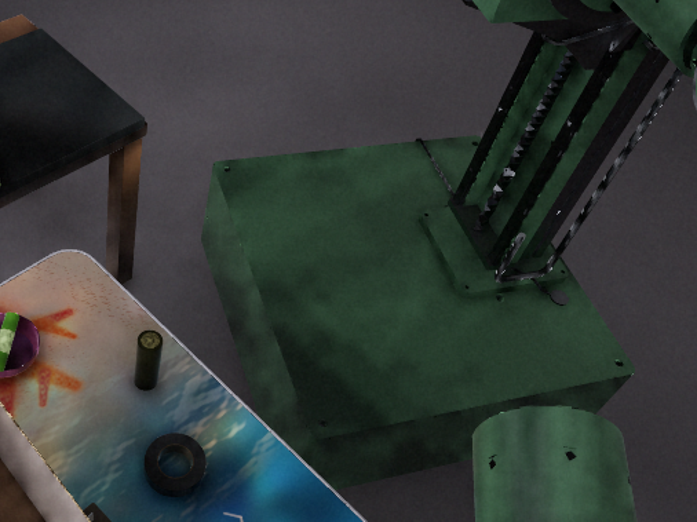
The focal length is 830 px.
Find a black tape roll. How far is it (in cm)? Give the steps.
Location: (188, 479)
Opposite edges: (174, 432), (174, 496)
Apparent span = 496 − 432 = 64 px
Actual span ≈ 6.1 cm
Distance = focal length × actual span / apparent span = 830 × 6.1 / 64 = 79.1 cm
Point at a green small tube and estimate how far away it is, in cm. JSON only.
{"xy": [6, 331], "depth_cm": 83.8}
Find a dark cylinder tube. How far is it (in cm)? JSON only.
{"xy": [149, 343], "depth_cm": 79.7}
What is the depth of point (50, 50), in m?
1.274
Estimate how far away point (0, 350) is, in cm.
82.8
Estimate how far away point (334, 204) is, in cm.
134.4
